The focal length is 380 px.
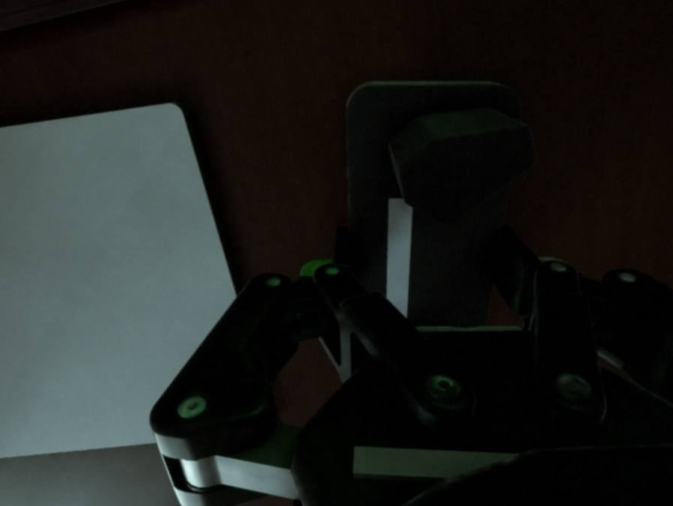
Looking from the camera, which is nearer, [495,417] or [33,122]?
[495,417]

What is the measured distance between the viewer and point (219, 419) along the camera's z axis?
7.5 centimetres

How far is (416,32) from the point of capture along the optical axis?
6.18 inches

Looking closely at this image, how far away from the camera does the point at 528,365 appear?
3.38 inches

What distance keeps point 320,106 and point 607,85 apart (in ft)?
0.416

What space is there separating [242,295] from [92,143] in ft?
0.391

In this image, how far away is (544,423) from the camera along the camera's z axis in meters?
0.072

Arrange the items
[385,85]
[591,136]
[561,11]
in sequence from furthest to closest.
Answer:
[591,136]
[561,11]
[385,85]

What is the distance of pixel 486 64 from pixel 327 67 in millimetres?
69

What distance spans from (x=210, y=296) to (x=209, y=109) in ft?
0.309

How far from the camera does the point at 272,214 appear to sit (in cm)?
19.3

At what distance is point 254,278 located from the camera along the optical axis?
4.74 inches

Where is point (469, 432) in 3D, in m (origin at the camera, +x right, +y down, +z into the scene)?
(0.025, 0.034, 0.071)

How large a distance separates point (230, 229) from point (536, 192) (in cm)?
15.5

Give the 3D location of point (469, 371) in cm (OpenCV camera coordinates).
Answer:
(3.0, 2.6, 8.5)

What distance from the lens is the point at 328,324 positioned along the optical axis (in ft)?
0.411

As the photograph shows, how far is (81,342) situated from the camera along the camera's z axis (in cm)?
22.1

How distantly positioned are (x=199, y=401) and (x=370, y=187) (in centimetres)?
9.3

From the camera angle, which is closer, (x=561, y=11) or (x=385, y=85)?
(x=385, y=85)

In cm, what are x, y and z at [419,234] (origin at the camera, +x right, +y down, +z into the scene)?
(3.3, -0.8, 15.0)

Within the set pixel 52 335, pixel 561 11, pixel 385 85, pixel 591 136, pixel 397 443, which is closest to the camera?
pixel 397 443

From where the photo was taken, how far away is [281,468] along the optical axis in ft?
0.244

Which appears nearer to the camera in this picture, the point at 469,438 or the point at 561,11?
the point at 469,438
